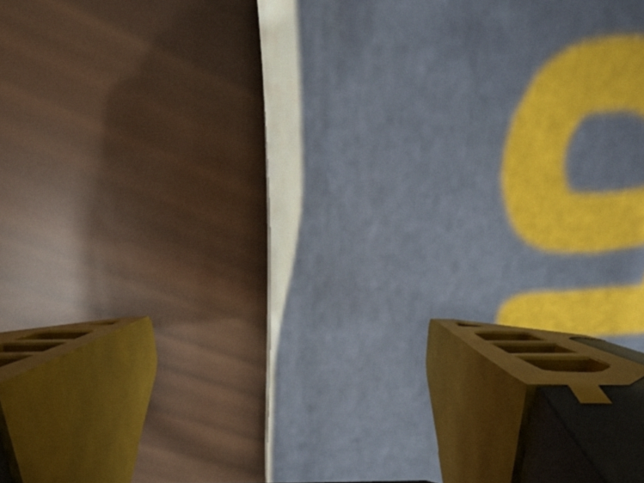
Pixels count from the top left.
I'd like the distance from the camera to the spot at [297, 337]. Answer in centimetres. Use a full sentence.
From the viewpoint of this photo, the spot at [297, 337] is 13.4 cm away.

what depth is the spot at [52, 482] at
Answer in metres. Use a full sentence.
The spot at [52, 482] appears at a camera distance of 0.076 m.

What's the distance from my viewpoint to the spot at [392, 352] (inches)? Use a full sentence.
The spot at [392, 352] appears at a camera distance of 5.5 in.

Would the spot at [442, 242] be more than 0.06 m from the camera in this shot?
yes

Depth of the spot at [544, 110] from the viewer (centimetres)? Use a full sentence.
From the viewpoint of this photo, the spot at [544, 110] is 12.5 cm away.

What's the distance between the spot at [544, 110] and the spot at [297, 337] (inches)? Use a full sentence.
As the crow flies, the spot at [544, 110] to the spot at [297, 337] is 3.2 in.

